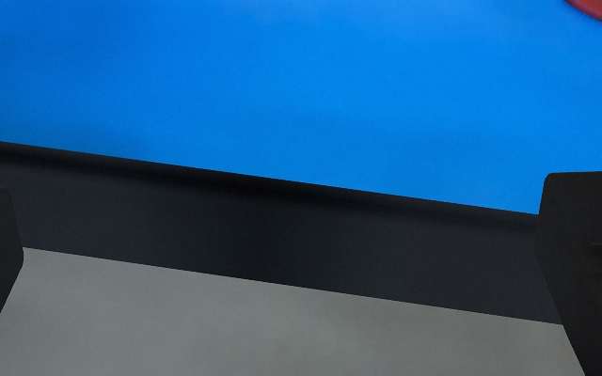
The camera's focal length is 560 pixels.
What distance is there between pixel (14, 266) and pixel (587, 339) in cm? No need to be exact. Write numbers in words. nine centimetres
Depth check: which is nearer the camera, pixel (14, 266) or pixel (599, 211)? pixel (599, 211)
Measure the straight-line distance from pixel (592, 285) to pixel (16, 270). Use cm. No need to be exact. Write numbers in words. nine centimetres
camera to pixel (592, 285) distance pls
Use cm. No need to be exact. Write numbers in words. eight centimetres
depth from camera for pixel (587, 339)
Use cm. No need to be exact. Write numbers in words. eight centimetres
